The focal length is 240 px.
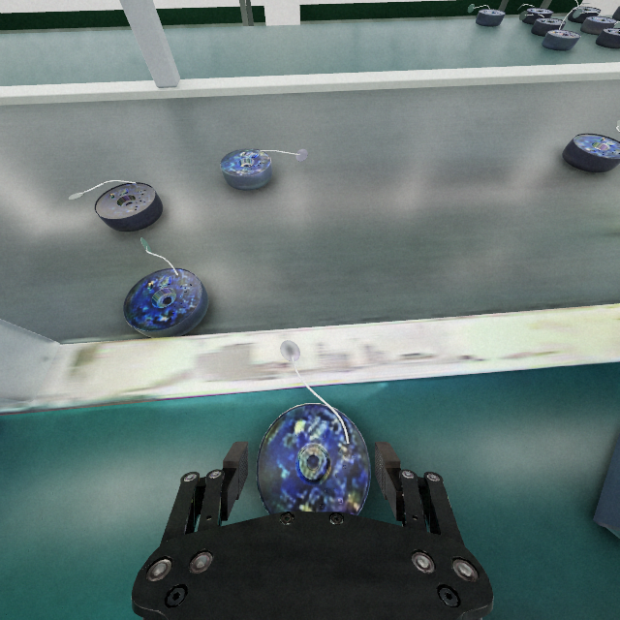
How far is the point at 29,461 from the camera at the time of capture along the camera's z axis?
155 mm

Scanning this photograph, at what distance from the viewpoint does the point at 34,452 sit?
15.7 cm

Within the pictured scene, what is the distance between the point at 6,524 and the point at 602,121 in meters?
0.830

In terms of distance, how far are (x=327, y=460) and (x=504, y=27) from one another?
108.3cm

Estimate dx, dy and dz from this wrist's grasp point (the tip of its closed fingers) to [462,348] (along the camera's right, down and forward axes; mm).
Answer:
(119, -51, 60)

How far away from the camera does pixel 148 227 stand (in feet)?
0.910

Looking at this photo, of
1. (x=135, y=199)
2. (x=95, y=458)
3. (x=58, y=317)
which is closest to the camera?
(x=95, y=458)

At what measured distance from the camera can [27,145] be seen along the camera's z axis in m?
0.368

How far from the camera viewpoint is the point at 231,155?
1.034ft

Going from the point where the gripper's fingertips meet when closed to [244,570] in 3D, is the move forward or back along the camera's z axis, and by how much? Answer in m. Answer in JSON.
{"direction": "back", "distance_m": 0.067}

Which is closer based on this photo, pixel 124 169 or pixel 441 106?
pixel 124 169

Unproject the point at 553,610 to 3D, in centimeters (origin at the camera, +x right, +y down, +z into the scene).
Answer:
(12.4, 15.3, 12.2)

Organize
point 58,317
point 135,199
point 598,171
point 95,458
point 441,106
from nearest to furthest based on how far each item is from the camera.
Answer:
1. point 95,458
2. point 58,317
3. point 135,199
4. point 598,171
5. point 441,106

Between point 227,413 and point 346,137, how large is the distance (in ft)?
1.368

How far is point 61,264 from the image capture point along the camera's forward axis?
250 mm

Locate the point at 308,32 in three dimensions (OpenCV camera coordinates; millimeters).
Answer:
(-4, -713, 617)

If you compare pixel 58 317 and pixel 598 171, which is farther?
pixel 598 171

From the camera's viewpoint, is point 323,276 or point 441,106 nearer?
point 323,276

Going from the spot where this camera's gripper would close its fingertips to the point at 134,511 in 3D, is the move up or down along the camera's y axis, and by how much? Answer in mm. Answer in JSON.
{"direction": "down", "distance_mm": 38}

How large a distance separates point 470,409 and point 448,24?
39.23 inches

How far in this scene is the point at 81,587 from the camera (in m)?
0.127

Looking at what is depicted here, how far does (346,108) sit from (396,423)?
20.01 inches

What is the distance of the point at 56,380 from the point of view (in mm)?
179

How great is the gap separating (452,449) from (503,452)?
1.27 inches

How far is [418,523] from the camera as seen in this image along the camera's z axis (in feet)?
0.264

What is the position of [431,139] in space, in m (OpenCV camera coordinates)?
(0.187, -0.262, 0.370)

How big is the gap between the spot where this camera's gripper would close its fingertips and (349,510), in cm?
3.2
